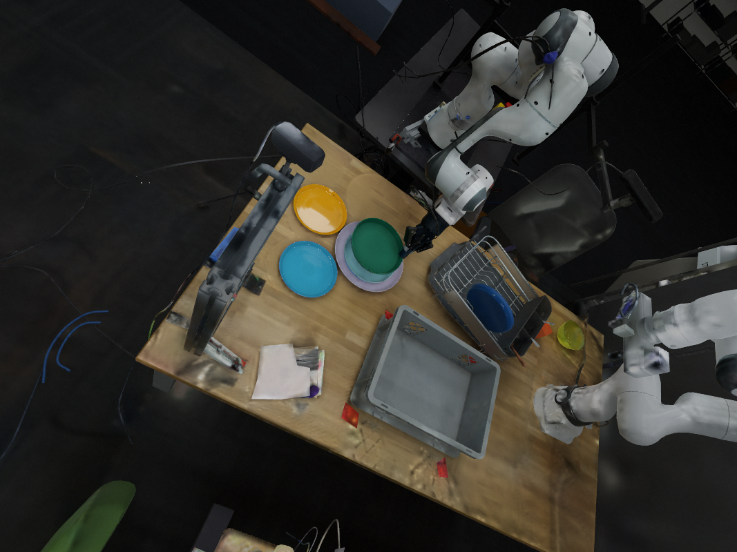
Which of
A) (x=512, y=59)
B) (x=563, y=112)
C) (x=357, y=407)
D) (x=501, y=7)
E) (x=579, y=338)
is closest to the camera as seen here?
(x=563, y=112)

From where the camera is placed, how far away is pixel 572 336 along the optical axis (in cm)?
159.2

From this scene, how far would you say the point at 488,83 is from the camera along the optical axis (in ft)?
3.950

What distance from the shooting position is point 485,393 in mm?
1193

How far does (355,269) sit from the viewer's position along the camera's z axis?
1.227 metres

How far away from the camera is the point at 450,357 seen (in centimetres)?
126.1

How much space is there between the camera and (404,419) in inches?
39.54

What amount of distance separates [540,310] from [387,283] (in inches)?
23.38

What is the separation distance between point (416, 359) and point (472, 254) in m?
0.494

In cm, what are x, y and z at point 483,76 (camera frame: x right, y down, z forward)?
(35.3, -61.0, 118.8)

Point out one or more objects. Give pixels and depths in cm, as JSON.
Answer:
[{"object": "cutlery caddy", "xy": [533, 317], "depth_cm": 134.8}, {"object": "white paper sheet", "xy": [275, 386], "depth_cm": 99.0}, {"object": "grey bin", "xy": [413, 386], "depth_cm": 118.5}, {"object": "green plate", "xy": [376, 253], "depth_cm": 121.0}, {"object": "grey dish rack", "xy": [451, 278], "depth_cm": 133.9}, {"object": "blue plate", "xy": [297, 267], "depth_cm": 114.0}]

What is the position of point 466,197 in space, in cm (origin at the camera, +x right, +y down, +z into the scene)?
(26.0, -20.8, 102.9)

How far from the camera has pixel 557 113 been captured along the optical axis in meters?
0.867

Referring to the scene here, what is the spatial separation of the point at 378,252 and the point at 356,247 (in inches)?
3.03

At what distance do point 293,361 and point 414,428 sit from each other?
1.314ft

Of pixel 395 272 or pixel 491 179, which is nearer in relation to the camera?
pixel 491 179

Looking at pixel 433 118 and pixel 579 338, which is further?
pixel 579 338

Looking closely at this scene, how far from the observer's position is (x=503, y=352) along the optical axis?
1.239 metres
